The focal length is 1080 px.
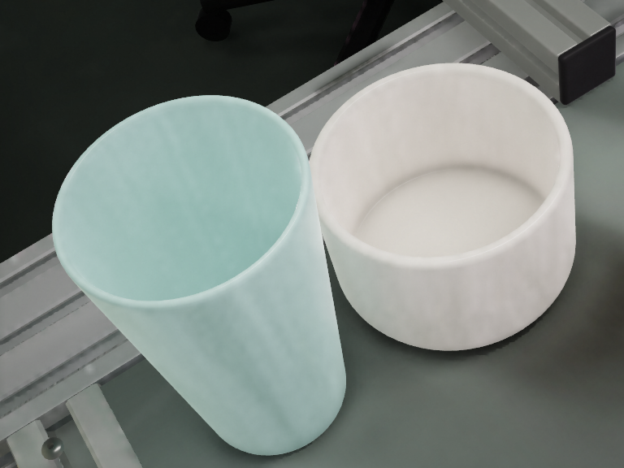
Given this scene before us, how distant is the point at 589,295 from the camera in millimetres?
433

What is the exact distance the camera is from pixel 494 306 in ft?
1.31

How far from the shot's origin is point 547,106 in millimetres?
409

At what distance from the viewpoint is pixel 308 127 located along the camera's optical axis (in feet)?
1.70

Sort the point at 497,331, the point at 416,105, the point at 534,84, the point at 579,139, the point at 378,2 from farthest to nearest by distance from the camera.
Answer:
the point at 378,2 > the point at 534,84 > the point at 579,139 > the point at 416,105 > the point at 497,331

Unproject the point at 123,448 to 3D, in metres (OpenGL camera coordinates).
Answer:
(-0.076, -0.086, -0.435)

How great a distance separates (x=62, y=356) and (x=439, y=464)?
0.17 m

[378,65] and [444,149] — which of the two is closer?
[444,149]

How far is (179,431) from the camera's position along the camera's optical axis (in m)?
0.43

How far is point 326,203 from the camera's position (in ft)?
1.36

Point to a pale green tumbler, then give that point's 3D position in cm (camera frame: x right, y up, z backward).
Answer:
[208, 179], at (-3.7, 1.9, -38.5)

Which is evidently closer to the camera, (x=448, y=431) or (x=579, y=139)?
(x=448, y=431)

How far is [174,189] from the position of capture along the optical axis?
38.5cm

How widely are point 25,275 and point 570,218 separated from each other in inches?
10.07

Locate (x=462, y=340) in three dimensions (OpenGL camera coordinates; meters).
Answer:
(0.058, -0.041, -0.416)

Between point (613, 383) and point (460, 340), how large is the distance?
0.06 metres

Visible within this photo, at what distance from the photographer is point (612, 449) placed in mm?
393

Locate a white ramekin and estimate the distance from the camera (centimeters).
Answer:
[461,170], 47.6 centimeters
